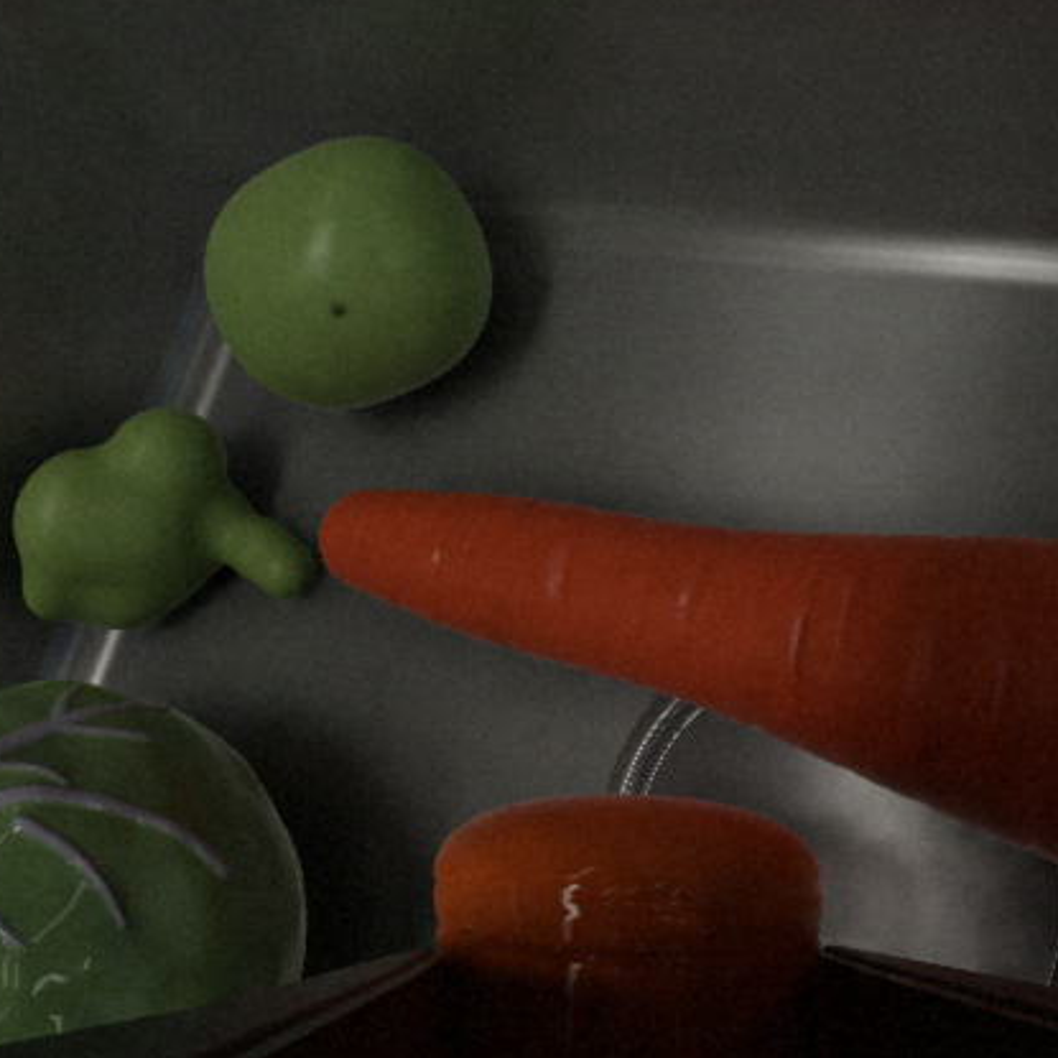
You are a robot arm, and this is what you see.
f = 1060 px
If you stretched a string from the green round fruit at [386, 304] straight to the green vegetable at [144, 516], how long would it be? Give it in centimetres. Around 4.4 cm, point to point.
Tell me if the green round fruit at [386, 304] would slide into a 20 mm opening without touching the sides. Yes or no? No
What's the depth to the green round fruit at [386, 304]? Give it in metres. Close to 0.124 m.
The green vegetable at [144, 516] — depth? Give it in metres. I'd estimate 0.137 m.
